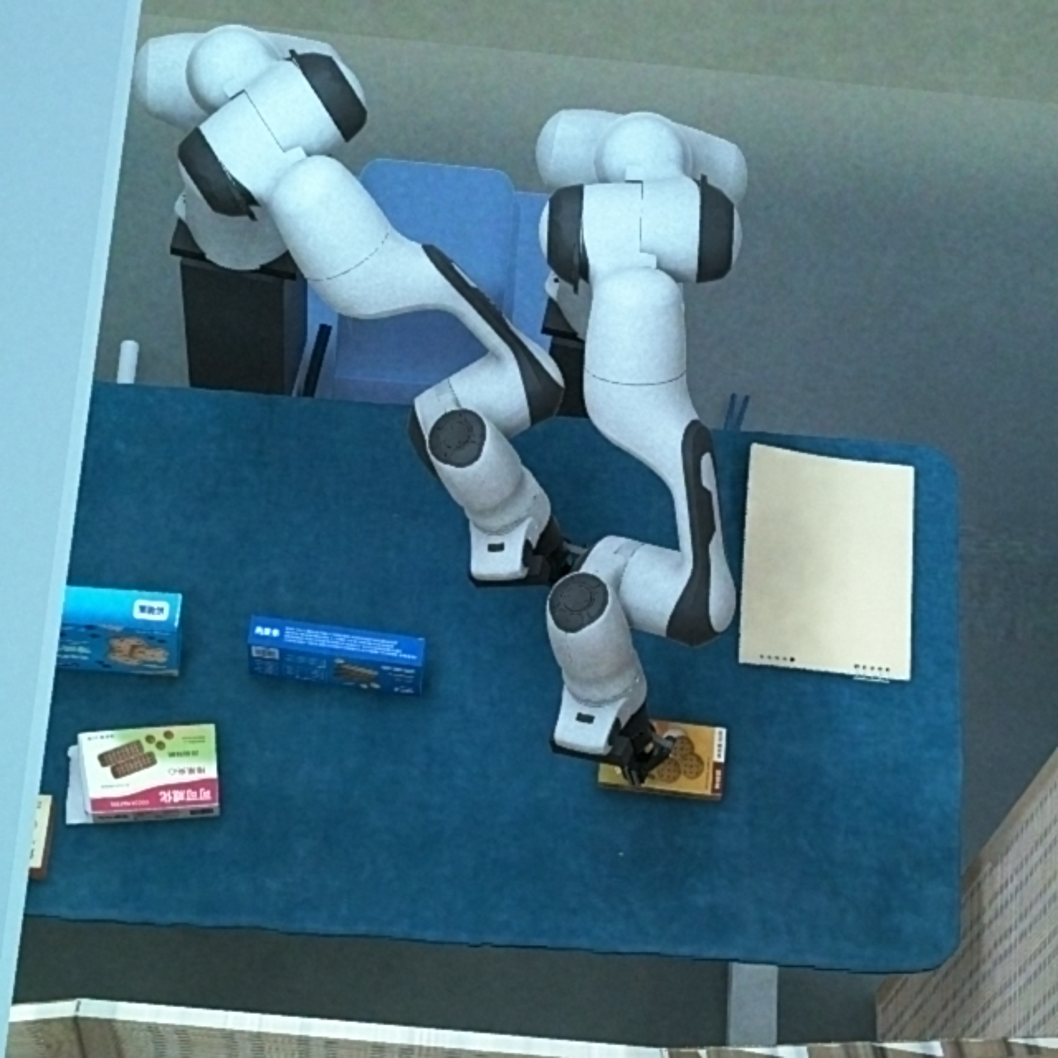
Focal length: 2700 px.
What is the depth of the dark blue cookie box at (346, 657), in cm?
321.9
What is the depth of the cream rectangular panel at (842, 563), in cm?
348.8
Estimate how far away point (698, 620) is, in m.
2.965
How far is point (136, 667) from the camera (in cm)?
329.5
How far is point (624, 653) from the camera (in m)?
2.982
